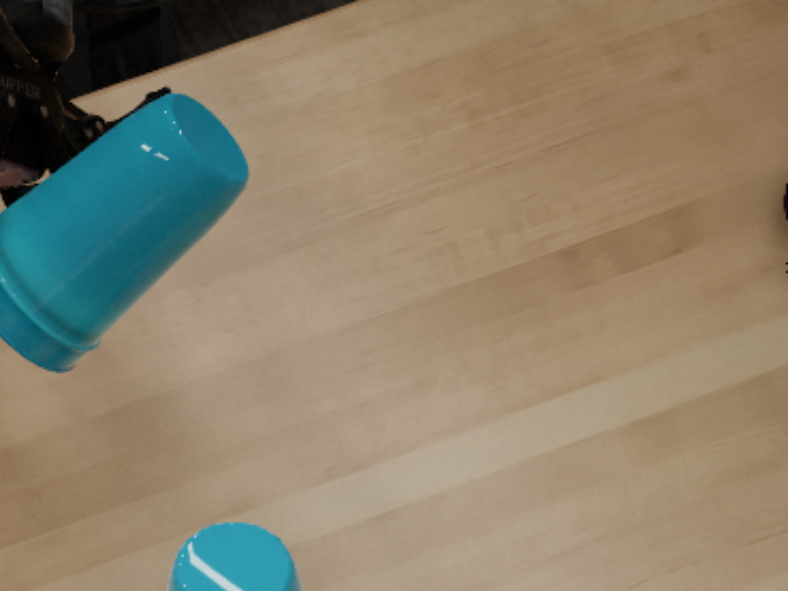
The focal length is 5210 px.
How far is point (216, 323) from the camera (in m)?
2.439
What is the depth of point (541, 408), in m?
2.402
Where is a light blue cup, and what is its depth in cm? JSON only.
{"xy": [62, 274], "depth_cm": 220.1}
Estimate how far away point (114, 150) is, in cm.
219.2
